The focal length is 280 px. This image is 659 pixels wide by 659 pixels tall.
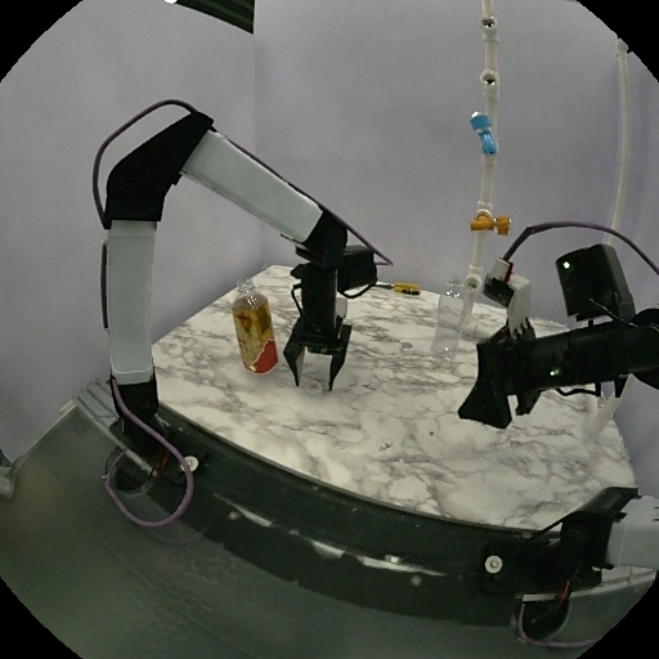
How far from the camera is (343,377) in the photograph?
53.7cm

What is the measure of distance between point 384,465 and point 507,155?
0.84 meters

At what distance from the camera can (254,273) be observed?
1.05 m

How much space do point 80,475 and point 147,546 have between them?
190 mm

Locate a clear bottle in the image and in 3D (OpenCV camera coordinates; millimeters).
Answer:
(451,309), at (232, -38, 507)

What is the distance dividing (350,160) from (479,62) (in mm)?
525

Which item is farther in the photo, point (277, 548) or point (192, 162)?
point (277, 548)

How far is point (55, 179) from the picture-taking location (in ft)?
1.00

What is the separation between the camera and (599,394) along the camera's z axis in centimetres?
17.6

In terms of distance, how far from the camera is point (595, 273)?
16.9cm

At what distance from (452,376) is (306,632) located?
1.661ft

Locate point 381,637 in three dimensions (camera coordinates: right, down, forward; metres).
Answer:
(0.056, 0.328, 0.169)

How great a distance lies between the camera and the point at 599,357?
0.553ft

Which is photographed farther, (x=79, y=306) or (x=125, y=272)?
(x=79, y=306)

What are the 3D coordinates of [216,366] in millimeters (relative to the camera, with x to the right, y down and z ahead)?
(-235, 76, 557)

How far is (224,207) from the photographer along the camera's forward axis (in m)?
0.80

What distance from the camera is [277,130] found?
787 mm

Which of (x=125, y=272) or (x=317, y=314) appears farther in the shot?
(x=317, y=314)
